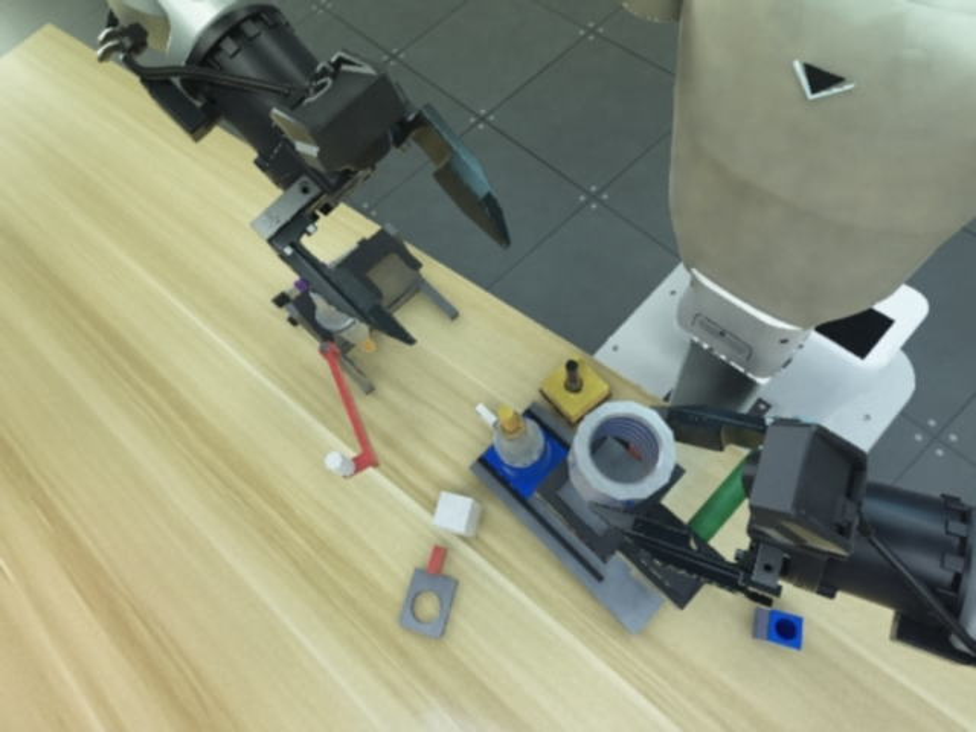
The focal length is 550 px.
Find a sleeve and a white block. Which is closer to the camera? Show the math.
Sleeve: pixel (662, 462), depth: about 25.0 cm
White block: pixel (447, 514), depth: about 49.9 cm
Comparison: 25.0 < 49.9
Answer: sleeve
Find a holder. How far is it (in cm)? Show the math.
Pixel: (516, 450)
Edge pixels: (507, 463), (529, 419)
Apparent size = sqrt((529 - 507)^2 + (463 - 419)^2) = 49 px
Physical size: about 4.4 cm
Distance = focal length * physical size / apparent size = 550 * 4.4 / 49 = 49.4 cm
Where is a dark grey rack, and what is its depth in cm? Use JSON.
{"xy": [375, 256], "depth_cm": 56.3}
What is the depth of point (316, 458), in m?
0.595
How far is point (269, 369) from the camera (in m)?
0.653
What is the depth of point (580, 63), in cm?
180.2
